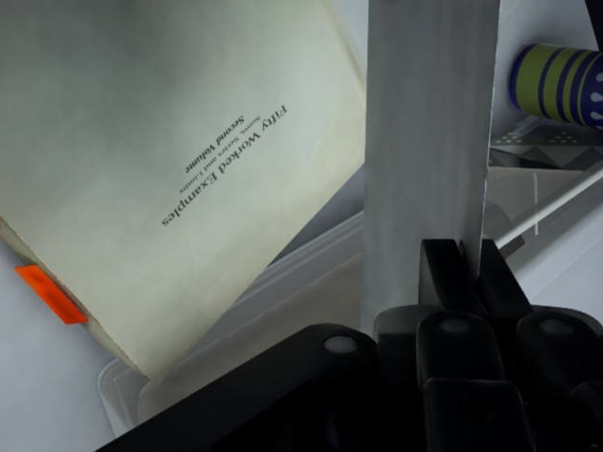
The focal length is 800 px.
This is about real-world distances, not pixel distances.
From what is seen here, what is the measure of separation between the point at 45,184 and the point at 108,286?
5.6 cm

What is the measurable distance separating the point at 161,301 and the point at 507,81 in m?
0.327

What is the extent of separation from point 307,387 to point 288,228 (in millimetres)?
303

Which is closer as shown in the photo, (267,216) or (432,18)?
(432,18)

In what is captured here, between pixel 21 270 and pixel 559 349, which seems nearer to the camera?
pixel 559 349

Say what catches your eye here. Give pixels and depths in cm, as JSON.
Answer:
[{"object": "blue spray bottle", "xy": [574, 94], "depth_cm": 53.5}]

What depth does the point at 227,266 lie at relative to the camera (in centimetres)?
39.0

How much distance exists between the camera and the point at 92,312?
345 mm

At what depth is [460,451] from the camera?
8.8 centimetres

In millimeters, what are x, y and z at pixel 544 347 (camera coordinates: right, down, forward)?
(36, 18, 118)

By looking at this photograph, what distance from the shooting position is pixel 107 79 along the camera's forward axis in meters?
0.321

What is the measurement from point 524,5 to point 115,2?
34.5 cm

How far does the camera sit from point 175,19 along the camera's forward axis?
1.098 ft

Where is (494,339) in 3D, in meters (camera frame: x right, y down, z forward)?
(0.029, 0.017, 0.120)

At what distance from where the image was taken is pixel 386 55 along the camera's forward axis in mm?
244

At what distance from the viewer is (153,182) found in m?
0.348

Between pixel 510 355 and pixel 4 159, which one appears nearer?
pixel 510 355

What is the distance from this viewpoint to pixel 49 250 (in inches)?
12.74
